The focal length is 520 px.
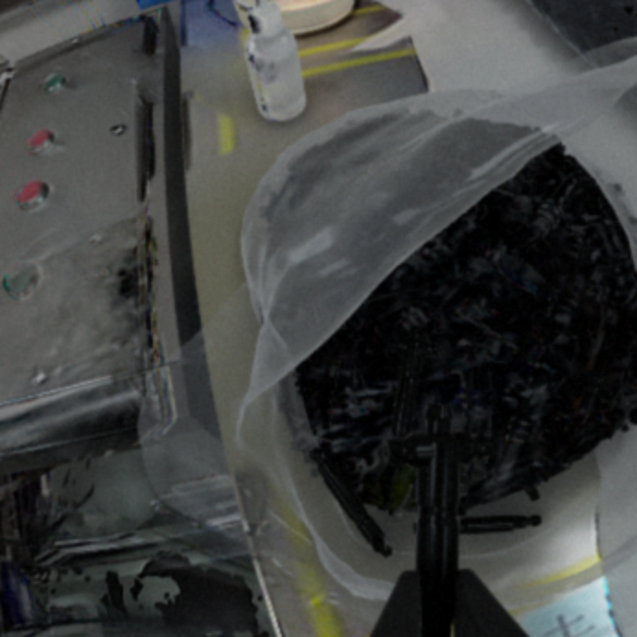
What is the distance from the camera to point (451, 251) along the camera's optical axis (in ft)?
0.714

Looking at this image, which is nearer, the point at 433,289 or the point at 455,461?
the point at 455,461

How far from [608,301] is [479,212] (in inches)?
2.79

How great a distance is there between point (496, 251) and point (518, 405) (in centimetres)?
6.6

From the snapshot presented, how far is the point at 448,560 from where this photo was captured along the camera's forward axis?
0.293 ft

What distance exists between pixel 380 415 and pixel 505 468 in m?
0.058

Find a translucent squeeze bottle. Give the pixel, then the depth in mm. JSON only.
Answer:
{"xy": [284, 65], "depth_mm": 306}

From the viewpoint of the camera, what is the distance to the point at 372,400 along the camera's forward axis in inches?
8.48

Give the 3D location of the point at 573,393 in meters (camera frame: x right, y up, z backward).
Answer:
(0.106, -0.035, -0.200)

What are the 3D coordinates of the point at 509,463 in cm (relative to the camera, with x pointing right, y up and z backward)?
(7.8, -6.3, -20.3)

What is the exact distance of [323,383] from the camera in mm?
228

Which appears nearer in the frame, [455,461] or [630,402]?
[455,461]

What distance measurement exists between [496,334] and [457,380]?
0.025m

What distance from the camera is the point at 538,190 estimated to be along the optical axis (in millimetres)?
216

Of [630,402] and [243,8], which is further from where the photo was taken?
[243,8]

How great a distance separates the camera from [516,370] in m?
0.203

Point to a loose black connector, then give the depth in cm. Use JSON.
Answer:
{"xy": [437, 505], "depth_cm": 9.0}

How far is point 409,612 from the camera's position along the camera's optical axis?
0.240ft

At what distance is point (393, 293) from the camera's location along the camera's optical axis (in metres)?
0.220
